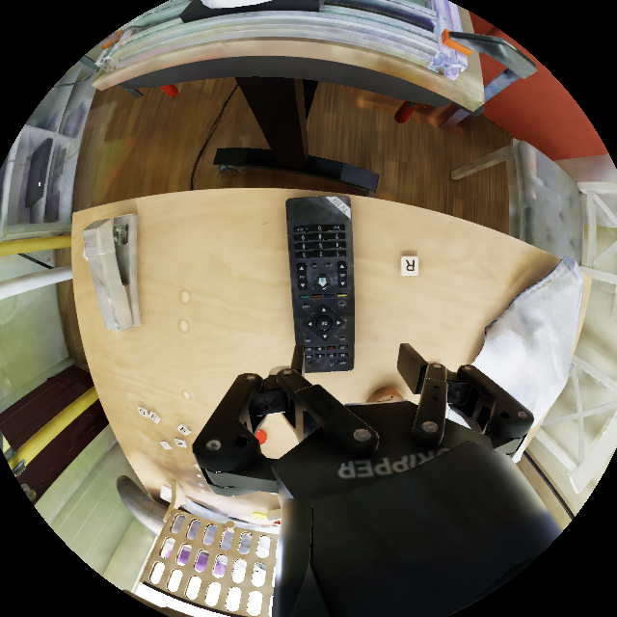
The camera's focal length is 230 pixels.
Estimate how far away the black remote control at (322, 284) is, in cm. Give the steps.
Real size ≈ 5.4 cm
Opposite edges: (291, 286), (354, 282)
Size in the image = √((354 − 291)² + (286 − 282)²) = 63 px
Depth = focal length × real size / size in the image = 230 × 5.4 / 63 = 19.7 cm
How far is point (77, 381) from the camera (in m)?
1.003
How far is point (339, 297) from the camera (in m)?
0.198
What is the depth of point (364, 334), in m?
0.233
